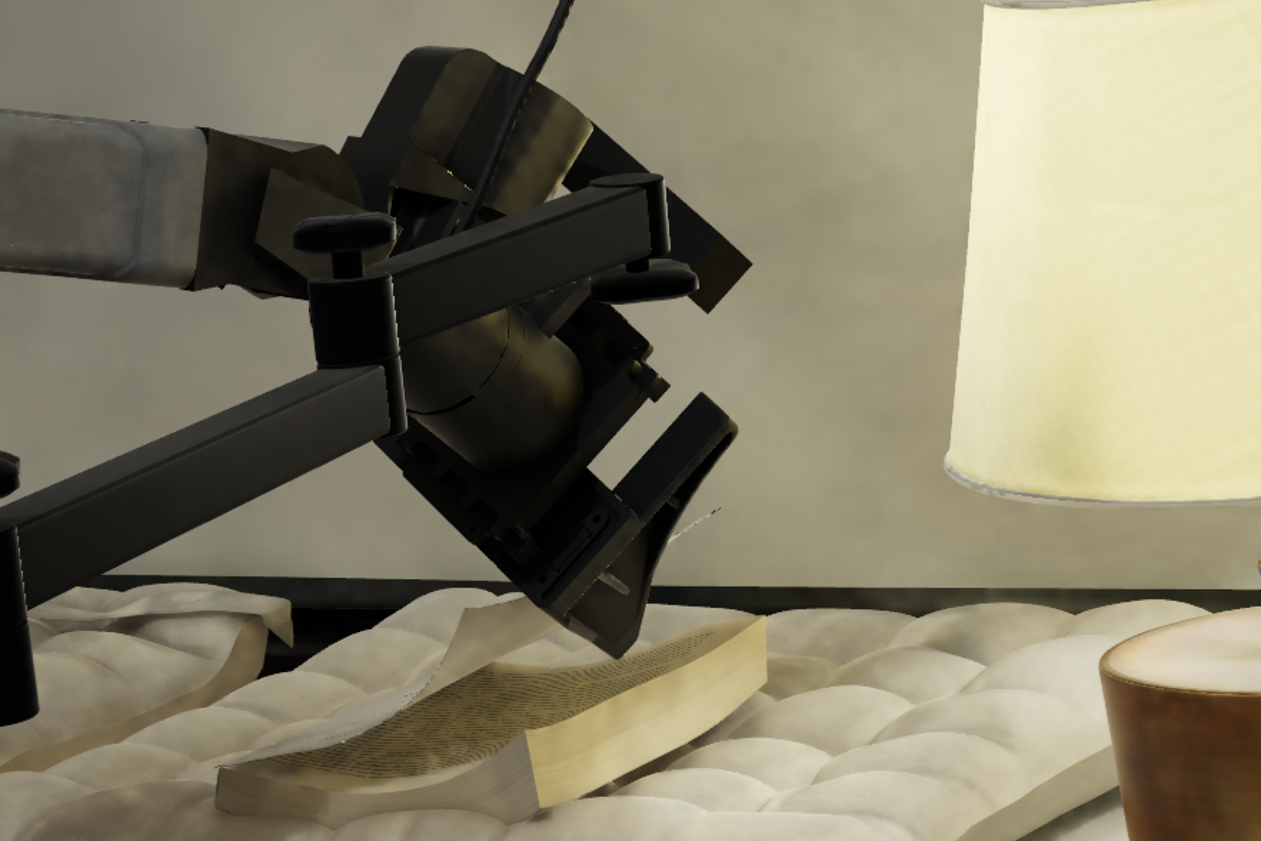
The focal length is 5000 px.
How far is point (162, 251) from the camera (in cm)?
173.1
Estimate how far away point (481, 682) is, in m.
2.065
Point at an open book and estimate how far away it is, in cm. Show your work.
Pixel: (496, 712)
Endpoints: (453, 638), (541, 813)
Span in pixels = √((541 - 453)² + (813 - 638)²) = 196 px
True span ≈ 7.4 cm
Depth = focal length · true span / span in pixels = 5000 · 7.4 / 196 = 188.8 cm
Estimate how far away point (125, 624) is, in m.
2.352
